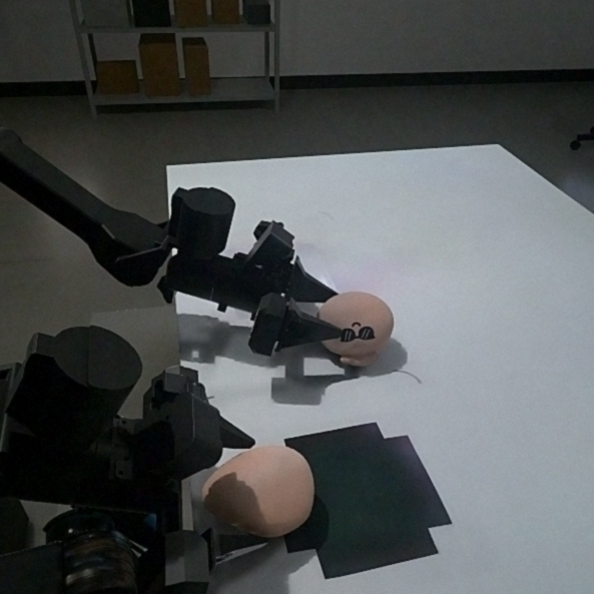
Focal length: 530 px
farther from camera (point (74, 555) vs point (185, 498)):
point (185, 498)
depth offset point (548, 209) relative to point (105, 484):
64 centimetres
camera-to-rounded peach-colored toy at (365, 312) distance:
62 centimetres
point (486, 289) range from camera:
79 centimetres
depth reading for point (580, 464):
55 centimetres
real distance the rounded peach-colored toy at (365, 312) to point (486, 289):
27 centimetres
